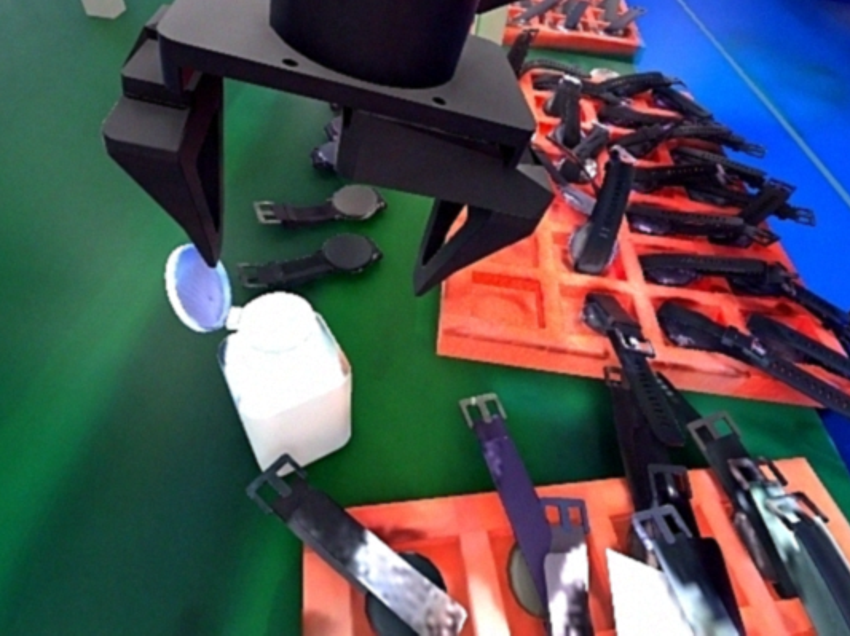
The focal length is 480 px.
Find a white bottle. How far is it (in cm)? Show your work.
Position in the image: (305, 420)
Opposite edges: (221, 367), (318, 315)
Apparent size = sqrt((318 - 221)**2 + (367 - 315)**2) = 110 px
Actual size ~ 6.0 cm
Depth = focal length * actual size / apparent size = 480 * 6.0 / 110 = 26.2 cm
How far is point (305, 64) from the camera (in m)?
0.12
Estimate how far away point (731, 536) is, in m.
0.28
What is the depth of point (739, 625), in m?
0.24
